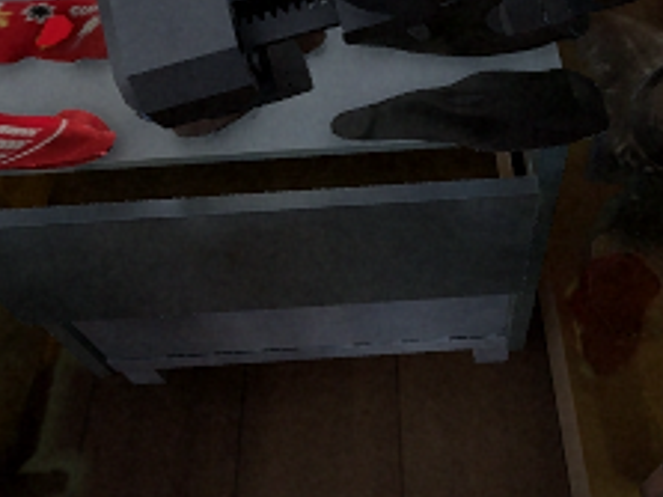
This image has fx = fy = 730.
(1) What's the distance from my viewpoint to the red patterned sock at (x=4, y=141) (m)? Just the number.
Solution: 0.461
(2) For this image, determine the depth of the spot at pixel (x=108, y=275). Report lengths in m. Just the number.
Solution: 0.526
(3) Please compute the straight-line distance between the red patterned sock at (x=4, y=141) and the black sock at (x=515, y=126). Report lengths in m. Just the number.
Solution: 0.307
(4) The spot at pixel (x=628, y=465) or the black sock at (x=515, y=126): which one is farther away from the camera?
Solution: spot at pixel (x=628, y=465)
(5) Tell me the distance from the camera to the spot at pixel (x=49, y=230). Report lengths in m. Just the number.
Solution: 0.476
